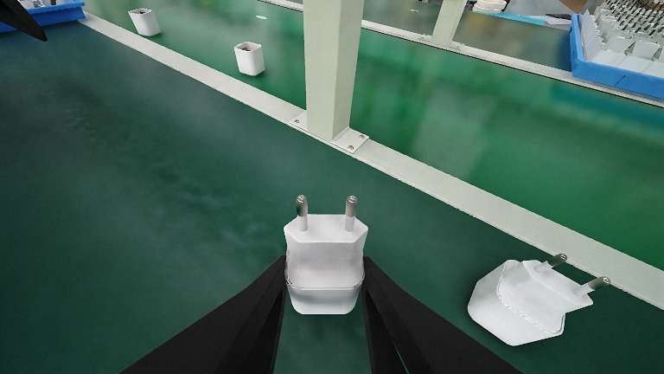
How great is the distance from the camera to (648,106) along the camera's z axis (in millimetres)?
414

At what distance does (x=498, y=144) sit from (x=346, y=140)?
0.682ft

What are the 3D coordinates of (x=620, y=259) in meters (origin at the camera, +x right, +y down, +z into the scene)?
(0.251, 0.063, 0.207)

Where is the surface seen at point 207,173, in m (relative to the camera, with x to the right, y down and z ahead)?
(-0.130, -0.014, 0.250)

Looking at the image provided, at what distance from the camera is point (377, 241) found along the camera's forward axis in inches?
8.18

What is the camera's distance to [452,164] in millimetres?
288

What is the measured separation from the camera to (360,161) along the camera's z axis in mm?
274

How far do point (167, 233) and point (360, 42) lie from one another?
54.8 centimetres

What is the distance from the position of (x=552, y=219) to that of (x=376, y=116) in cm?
23.5

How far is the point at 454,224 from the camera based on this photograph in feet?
0.73

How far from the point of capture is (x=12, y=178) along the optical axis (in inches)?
9.16

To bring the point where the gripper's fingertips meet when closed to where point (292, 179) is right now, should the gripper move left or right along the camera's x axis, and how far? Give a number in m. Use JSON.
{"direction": "left", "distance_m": 0.038}

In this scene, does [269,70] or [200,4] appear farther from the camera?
[200,4]

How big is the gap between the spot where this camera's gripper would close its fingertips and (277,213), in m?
0.12

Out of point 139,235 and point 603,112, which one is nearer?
point 139,235

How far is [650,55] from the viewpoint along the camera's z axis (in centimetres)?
41.0

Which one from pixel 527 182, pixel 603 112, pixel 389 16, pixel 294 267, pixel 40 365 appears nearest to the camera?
pixel 294 267

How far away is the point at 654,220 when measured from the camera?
247 mm

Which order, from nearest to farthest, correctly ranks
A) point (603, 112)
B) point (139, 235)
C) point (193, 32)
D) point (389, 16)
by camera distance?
point (139, 235) → point (603, 112) → point (193, 32) → point (389, 16)

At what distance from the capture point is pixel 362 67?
0.46m

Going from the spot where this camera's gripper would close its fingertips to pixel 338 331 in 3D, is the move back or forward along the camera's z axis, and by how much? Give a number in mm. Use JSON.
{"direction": "forward", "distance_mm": 47}

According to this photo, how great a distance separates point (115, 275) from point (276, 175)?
0.15m

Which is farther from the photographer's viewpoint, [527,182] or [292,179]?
[527,182]

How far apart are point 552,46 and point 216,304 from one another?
2.831ft

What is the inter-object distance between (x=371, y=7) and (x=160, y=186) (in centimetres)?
81.4

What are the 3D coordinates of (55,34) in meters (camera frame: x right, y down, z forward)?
(-0.553, -0.305, 0.476)

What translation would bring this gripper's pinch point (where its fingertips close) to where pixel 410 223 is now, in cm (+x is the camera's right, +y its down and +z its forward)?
(7.6, -0.4, 10.7)
